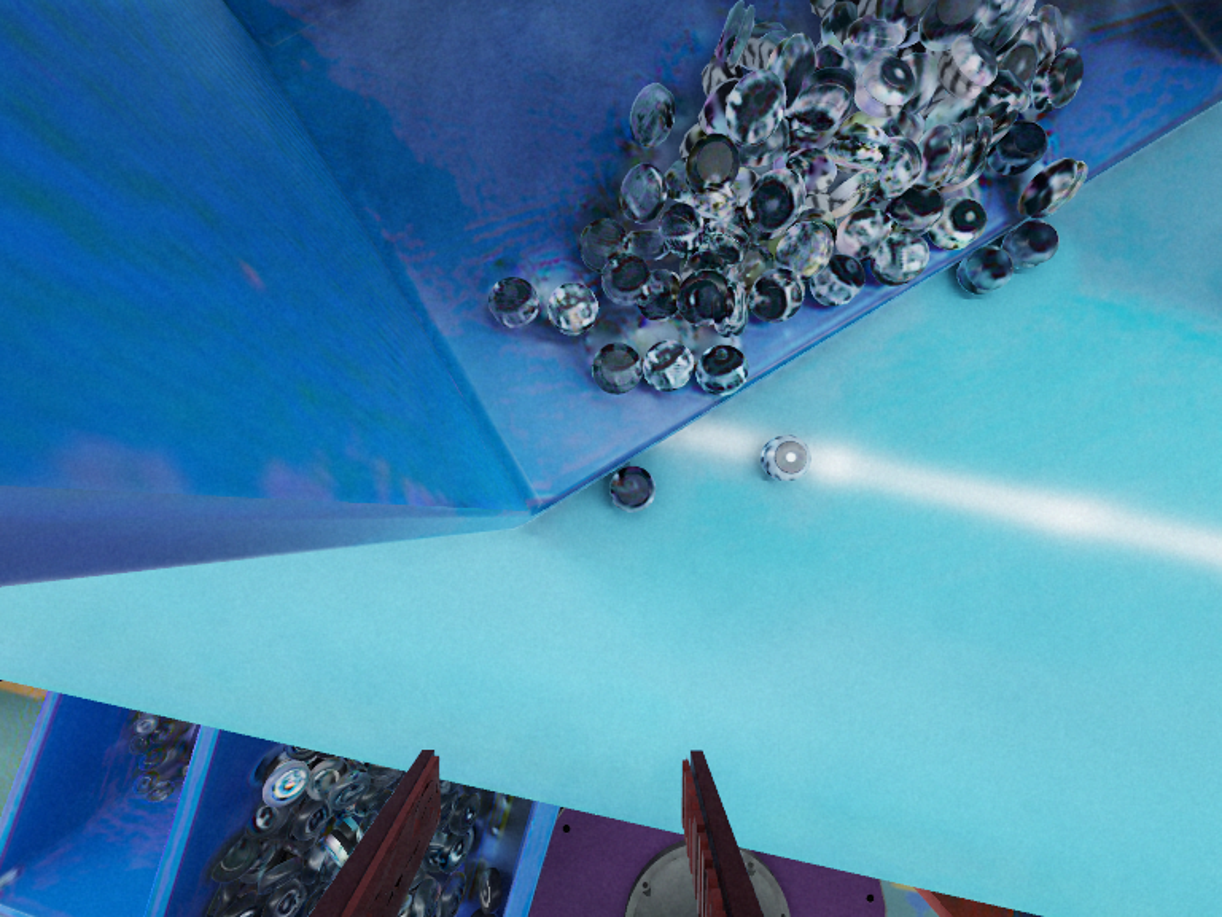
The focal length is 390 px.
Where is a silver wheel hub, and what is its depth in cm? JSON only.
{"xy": [796, 460], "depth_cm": 18.6}
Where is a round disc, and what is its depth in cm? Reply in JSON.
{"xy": [844, 280], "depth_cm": 17.5}
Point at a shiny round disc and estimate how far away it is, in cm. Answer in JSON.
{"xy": [1023, 252], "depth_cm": 19.4}
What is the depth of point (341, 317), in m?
0.100
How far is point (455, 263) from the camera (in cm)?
19.1
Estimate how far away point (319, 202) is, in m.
0.140
